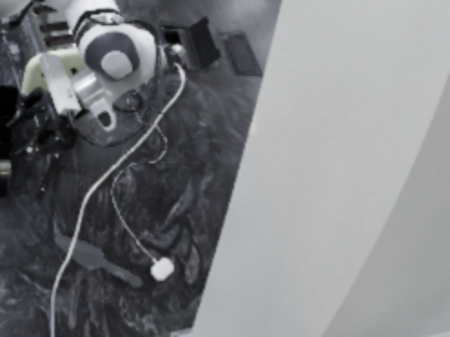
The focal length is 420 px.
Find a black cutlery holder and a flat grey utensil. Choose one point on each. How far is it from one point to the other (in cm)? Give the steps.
Black cutlery holder: pixel (2, 104), depth: about 103.4 cm
Flat grey utensil: pixel (80, 254), depth: about 98.4 cm
Difference across the image: about 44.6 cm
Depth difference = 103.4 - 98.4 = 5.0 cm
Straight-line distance = sqrt(difference across the image^2 + depth difference^2) = sqrt(44.6^2 + 5.0^2) = 44.9 cm
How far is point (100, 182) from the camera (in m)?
1.08
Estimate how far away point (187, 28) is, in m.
1.47
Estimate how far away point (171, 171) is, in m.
1.18
